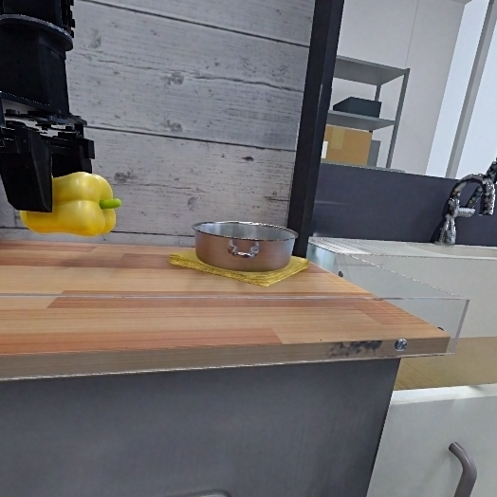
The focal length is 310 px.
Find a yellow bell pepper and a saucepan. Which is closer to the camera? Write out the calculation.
Yellow bell pepper: pixel (82, 203), depth ≈ 21.1 cm
Saucepan: pixel (259, 241), depth ≈ 24.7 cm
Depths: 21.1 < 24.7
Closer to the camera: yellow bell pepper
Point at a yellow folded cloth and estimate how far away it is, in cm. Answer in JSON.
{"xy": [188, 261], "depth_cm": 28.4}
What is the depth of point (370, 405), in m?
0.208
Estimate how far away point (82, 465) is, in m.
0.170
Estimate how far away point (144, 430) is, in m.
0.172
